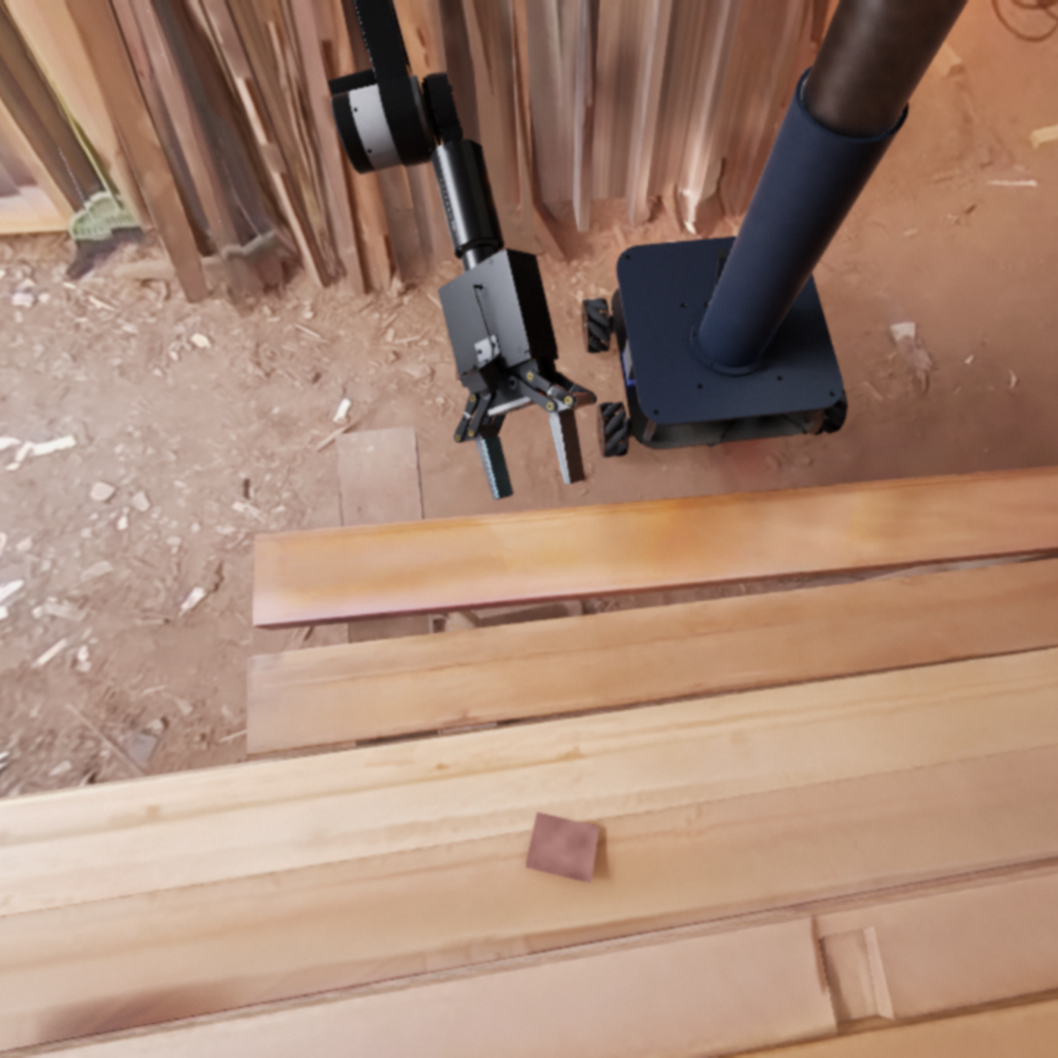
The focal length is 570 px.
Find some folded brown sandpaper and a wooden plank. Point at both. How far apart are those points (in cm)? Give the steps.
Folded brown sandpaper: at (576, 844), depth ≈ 55.8 cm
Wooden plank: at (958, 520), depth ≈ 67.8 cm
Difference in the image plane ≈ 55.8 cm
Depth difference = 67.8 − 55.8 = 12.0 cm
Straight-line distance = √(difference in the image plane² + depth difference²) = √(55.8² + 12.0²) = 57.1 cm
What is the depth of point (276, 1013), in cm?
51.6
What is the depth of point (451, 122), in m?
0.491
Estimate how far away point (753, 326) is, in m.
1.163
